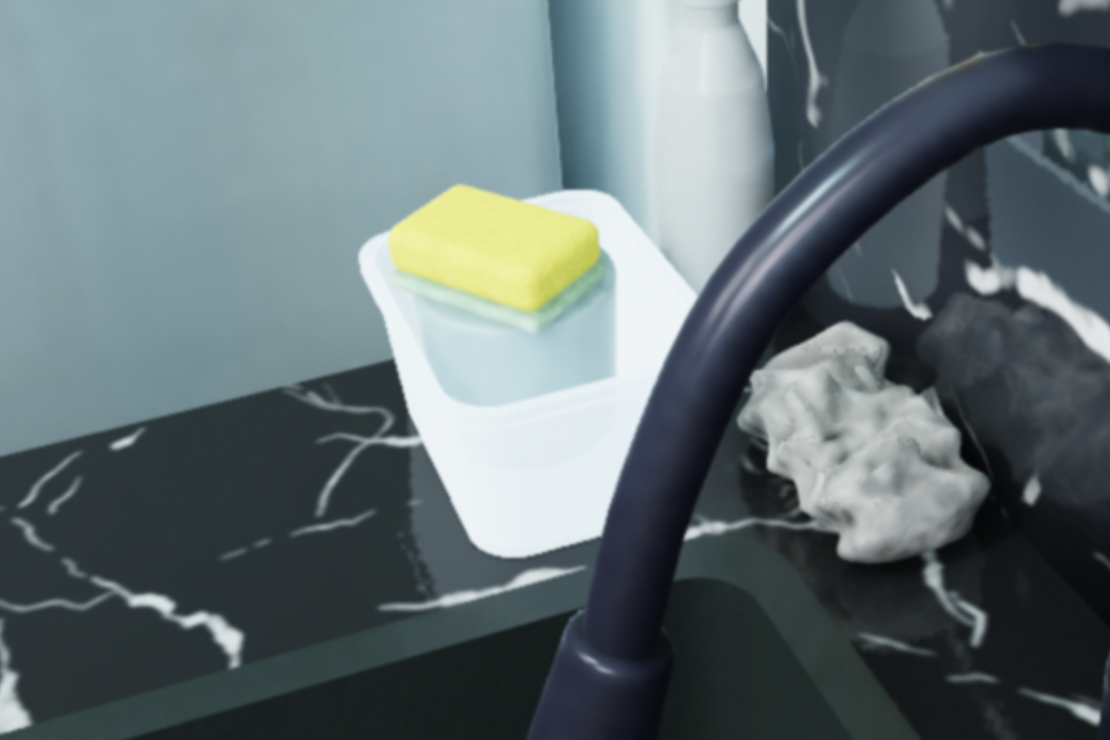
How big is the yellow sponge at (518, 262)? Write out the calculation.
Real size ≈ 8.1 cm
Endpoints: (399, 222), (593, 287)
Size in the image = √((593 - 399)² + (287 - 222)²) = 205 px
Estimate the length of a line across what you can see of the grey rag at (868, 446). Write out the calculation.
Real size ≈ 6.4 cm
Endpoints: (799, 495), (937, 399)
Size in the image = √((937 - 799)² + (495 - 399)²) = 168 px
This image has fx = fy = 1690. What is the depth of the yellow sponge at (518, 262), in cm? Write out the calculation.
Depth = focal length × real size / size in the image = 1690 × 8.1 / 205 = 66.8 cm
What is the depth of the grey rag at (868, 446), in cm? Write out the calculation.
Depth = focal length × real size / size in the image = 1690 × 6.4 / 168 = 64.4 cm
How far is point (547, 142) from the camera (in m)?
0.937
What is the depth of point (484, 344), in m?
0.655
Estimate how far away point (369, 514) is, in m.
0.679
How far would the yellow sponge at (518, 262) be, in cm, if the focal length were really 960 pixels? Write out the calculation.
Depth = focal length × real size / size in the image = 960 × 8.1 / 205 = 37.9 cm
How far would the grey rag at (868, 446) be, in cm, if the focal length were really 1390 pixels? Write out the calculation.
Depth = focal length × real size / size in the image = 1390 × 6.4 / 168 = 53.0 cm
